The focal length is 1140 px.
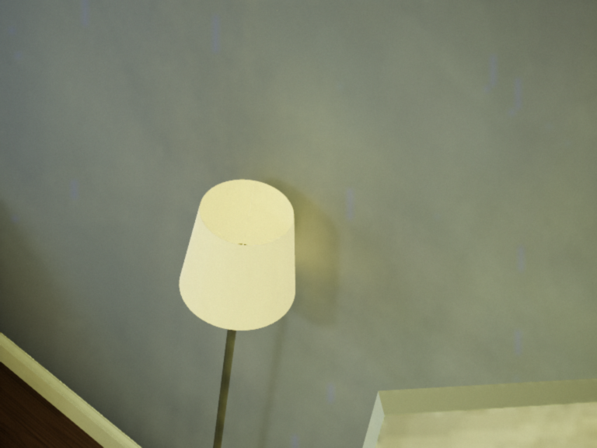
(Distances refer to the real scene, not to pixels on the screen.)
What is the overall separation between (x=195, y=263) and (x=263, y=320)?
0.611ft

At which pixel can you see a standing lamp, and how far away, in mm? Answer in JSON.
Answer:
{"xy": [235, 225], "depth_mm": 2460}

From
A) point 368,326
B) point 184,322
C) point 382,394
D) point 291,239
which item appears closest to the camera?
point 382,394

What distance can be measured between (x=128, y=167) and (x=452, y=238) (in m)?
0.929

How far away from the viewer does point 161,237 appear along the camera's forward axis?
2800 mm

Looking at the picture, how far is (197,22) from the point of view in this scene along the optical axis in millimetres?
2306

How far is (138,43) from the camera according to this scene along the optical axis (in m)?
2.467

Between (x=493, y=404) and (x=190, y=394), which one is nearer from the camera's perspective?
(x=493, y=404)

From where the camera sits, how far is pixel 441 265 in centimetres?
220.2

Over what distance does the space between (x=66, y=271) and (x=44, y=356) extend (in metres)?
0.494

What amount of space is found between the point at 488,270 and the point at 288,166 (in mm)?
482

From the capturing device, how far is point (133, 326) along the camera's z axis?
311.7 cm

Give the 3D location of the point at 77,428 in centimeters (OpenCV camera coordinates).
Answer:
(-70.9, 65.4, 365.1)

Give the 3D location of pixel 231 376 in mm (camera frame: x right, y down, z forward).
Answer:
(-172, 391, 2917)

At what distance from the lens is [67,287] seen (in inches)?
128.07

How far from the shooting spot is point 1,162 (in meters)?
3.133

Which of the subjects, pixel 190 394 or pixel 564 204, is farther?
pixel 190 394

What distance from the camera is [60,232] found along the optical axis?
10.225 ft
